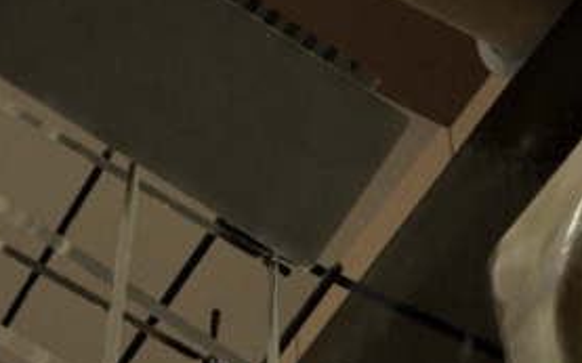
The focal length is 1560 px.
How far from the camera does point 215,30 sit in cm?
19.5

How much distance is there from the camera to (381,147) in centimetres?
19.9

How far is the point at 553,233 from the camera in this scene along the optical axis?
0.461 m

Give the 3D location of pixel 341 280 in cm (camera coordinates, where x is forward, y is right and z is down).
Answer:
(52.0, 1.7, 3.3)

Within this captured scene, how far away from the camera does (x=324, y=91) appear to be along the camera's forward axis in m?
0.197

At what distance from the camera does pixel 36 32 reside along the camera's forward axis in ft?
0.637

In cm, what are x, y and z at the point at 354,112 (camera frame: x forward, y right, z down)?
(19.8, 0.8, -0.9)

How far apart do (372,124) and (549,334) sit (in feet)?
0.822

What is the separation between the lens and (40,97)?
0.196 meters

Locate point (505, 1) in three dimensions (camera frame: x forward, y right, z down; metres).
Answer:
(0.634, 0.085, -0.072)

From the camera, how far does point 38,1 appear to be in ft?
0.635

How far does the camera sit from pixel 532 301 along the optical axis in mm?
454

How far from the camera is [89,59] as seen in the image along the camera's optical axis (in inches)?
7.68
